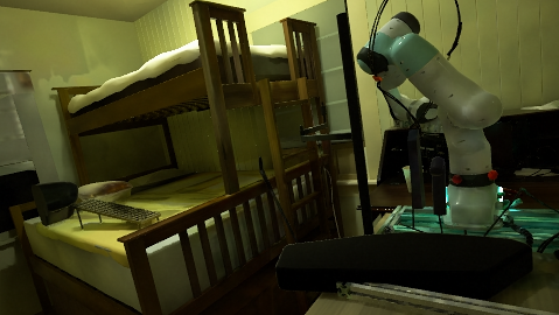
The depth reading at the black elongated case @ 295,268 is 0.827 metres.
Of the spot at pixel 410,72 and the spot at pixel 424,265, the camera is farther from the spot at pixel 410,72.
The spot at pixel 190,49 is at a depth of 1.528 metres.
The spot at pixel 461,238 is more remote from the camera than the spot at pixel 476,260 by 0.117 metres.
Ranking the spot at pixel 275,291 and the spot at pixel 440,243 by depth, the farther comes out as the spot at pixel 275,291.
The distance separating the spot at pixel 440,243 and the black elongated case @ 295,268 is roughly 0.386 metres.
